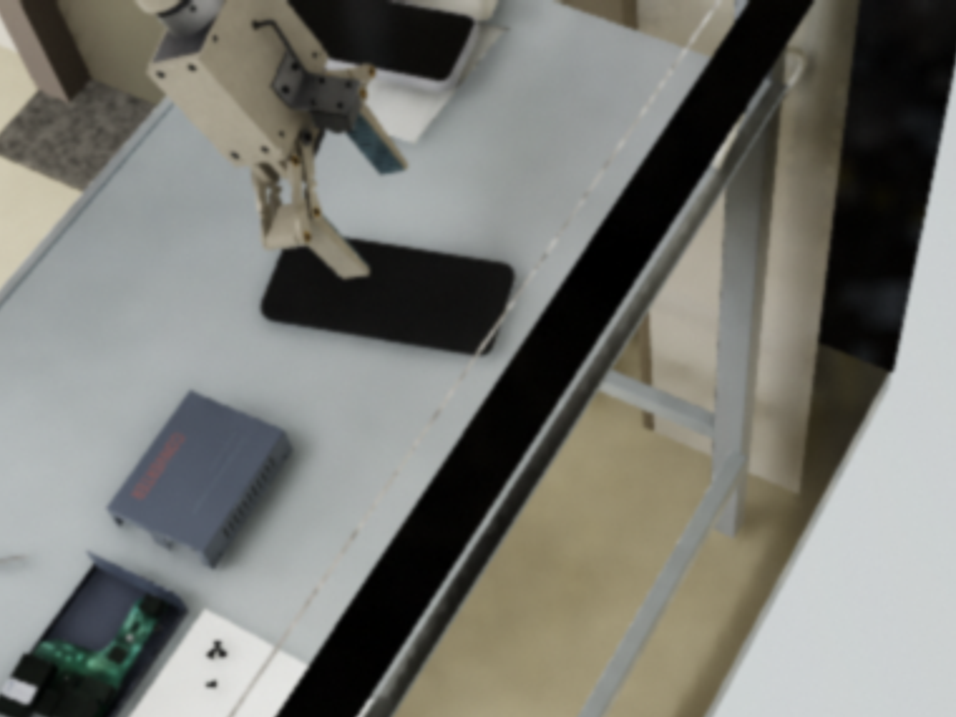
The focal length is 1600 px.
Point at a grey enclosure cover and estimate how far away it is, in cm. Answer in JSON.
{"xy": [200, 471], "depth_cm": 99.9}
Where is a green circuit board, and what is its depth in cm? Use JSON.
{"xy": [49, 675], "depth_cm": 95.1}
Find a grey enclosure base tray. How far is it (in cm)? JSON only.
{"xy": [91, 612], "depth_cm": 98.3}
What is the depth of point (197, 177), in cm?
114.7
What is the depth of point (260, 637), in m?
0.971
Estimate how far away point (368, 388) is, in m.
1.052
